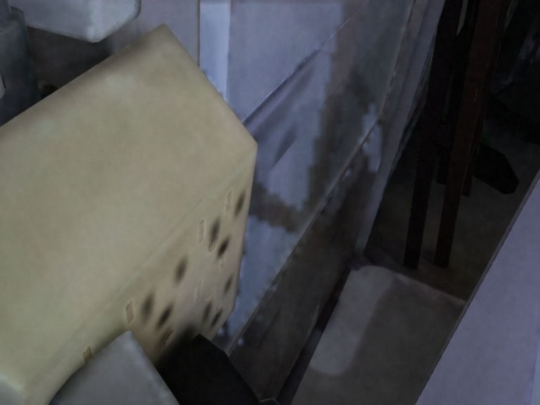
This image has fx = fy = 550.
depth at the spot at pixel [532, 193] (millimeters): 429
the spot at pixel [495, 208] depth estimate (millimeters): 1655
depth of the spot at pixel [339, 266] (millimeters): 1308
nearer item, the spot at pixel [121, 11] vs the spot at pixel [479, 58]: spot at pixel [121, 11]
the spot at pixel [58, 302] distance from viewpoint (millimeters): 102
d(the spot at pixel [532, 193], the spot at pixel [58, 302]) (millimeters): 408
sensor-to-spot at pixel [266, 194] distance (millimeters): 532
